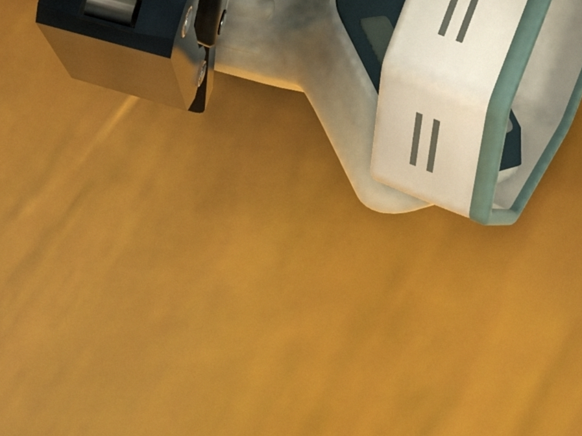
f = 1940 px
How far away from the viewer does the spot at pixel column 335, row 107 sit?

Approx. 0.438 metres

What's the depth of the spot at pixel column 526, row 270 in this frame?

Approx. 0.489 metres

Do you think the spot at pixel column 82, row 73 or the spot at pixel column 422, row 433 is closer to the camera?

The spot at pixel column 82, row 73

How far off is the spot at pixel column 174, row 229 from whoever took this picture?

Approx. 0.490 metres

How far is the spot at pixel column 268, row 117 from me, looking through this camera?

Approx. 0.505 metres

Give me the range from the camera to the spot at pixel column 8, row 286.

Approx. 0.481 metres

